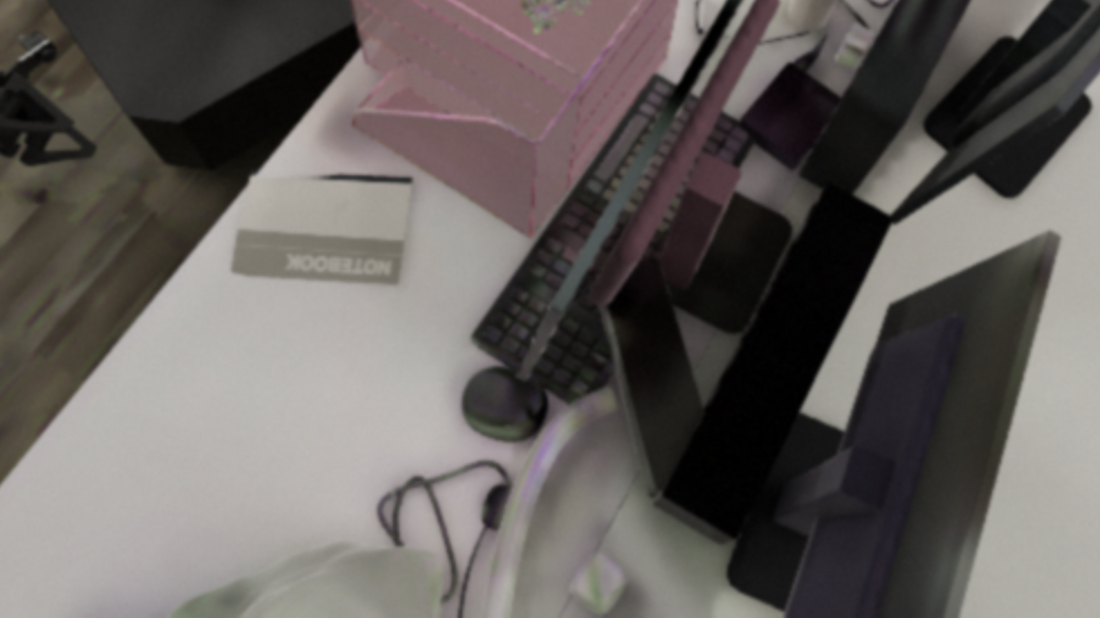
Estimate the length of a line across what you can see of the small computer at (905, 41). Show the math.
Physical size ≈ 7.5 cm
Endpoints: (880, 27), (938, 60)
Apparent size = √((938 - 880)² + (60 - 27)²) = 67 px
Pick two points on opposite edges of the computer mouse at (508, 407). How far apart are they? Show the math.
Physical size ≈ 9.7 cm
Endpoints: (466, 386), (542, 424)
Apparent size = √((542 - 466)² + (424 - 386)²) = 85 px
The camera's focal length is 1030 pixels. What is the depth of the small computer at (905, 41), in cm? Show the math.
Depth = focal length × physical size / apparent size = 1030 × 7.5 / 67 = 115.3 cm
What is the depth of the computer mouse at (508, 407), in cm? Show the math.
Depth = focal length × physical size / apparent size = 1030 × 9.7 / 85 = 117.5 cm
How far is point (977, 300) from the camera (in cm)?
94.5
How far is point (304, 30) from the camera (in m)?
1.926
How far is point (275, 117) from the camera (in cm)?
201.7
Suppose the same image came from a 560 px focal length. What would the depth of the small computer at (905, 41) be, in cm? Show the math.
Depth = focal length × physical size / apparent size = 560 × 7.5 / 67 = 62.7 cm
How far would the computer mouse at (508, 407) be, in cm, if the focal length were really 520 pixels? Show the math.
Depth = focal length × physical size / apparent size = 520 × 9.7 / 85 = 59.3 cm
